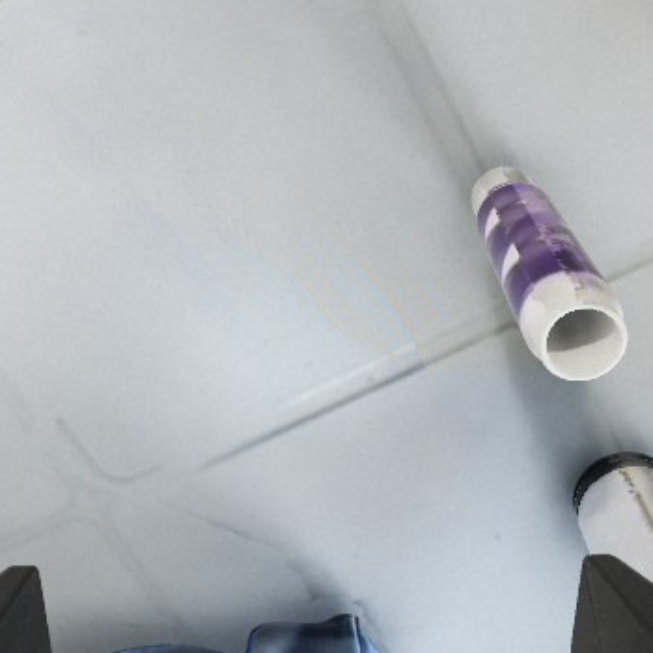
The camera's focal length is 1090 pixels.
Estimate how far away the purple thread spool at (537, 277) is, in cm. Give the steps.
Physical span ≈ 1.2 cm
Opposite edges: (507, 298), (582, 248)
Apparent span = sqrt((582 - 507)^2 + (298 - 248)^2) = 90 px
Depth = focal length * physical span / apparent span = 1090 * 1.2 / 90 = 14.5 cm
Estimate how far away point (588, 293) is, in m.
0.138
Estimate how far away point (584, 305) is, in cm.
13.5
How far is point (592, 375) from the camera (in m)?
0.140
